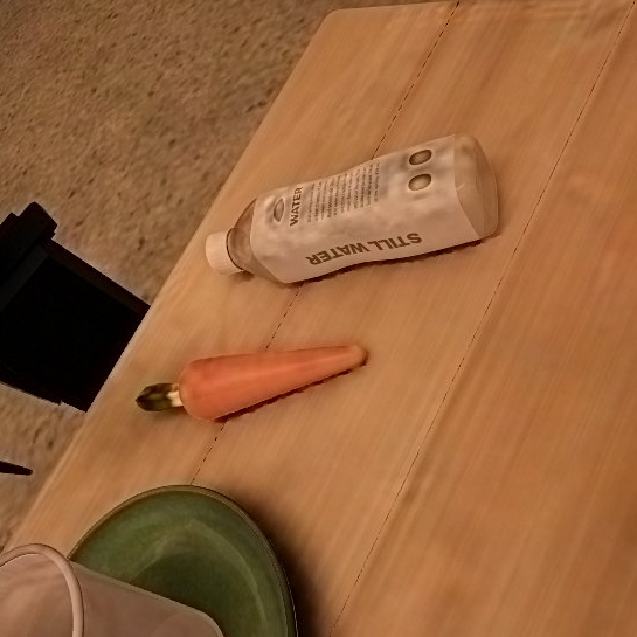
Report the depth value at the white bottle seen at (379, 213). Tell me briefly.
Answer:
Close to 40.9 centimeters.
Point (75, 463) is it farther from camera than point (423, 167)? Write 1 for yes and 0 for no.
Answer:
1
Check whether point (554, 513) lies at a greater depth than the orange carrot seen at (215, 395). Write 1 for yes and 0 for no.
Answer:
0
Between point (400, 568) and point (152, 427), what's closest to the camera? Tell me briefly.
Answer:
Point (400, 568) is nearer.
